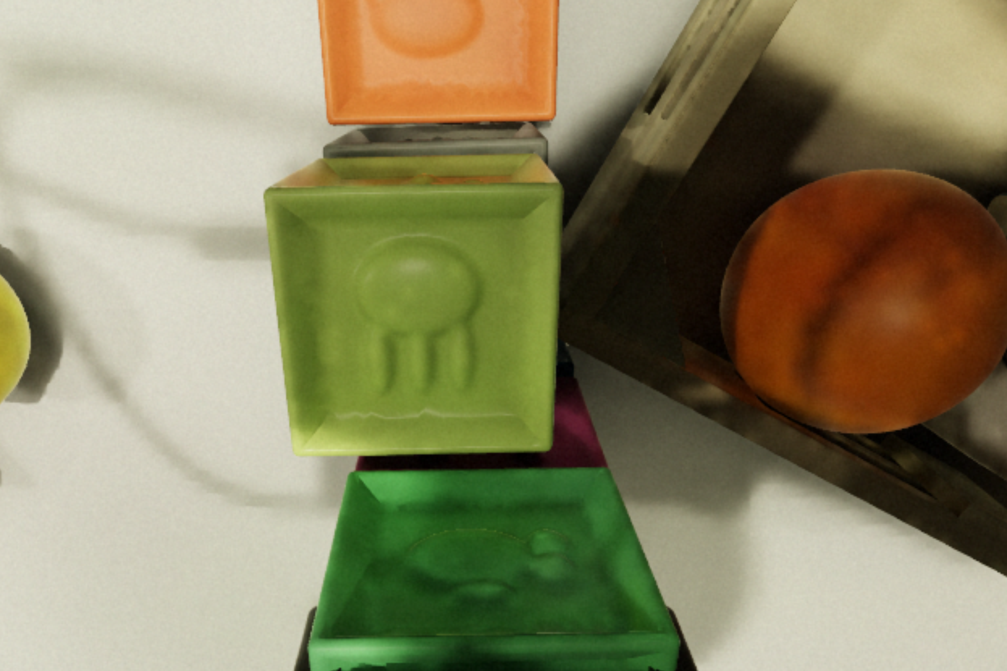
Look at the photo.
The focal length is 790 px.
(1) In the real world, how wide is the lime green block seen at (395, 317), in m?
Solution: Best guess: 0.053 meters.
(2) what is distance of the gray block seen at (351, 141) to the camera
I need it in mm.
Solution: That's 211 millimeters.
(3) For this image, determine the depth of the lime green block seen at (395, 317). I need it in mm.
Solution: Somewhere near 152 millimeters.
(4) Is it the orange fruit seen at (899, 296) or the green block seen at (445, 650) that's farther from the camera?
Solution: The more distant is the orange fruit.
